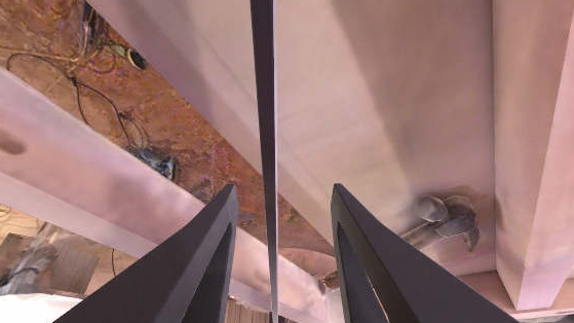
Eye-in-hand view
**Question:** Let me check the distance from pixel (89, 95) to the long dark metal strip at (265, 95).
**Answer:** 149.5 cm

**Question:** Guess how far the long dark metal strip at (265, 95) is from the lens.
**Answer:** 9.1 cm

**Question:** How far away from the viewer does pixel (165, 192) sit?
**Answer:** 31.5 cm

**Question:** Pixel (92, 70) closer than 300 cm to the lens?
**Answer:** Yes

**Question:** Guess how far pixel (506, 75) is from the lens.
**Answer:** 20.4 cm

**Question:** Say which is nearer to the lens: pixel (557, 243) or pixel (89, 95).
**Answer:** Pixel (557, 243)

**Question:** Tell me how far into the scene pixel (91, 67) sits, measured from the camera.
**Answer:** 116.2 cm

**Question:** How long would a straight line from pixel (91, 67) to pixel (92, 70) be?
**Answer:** 1.4 cm

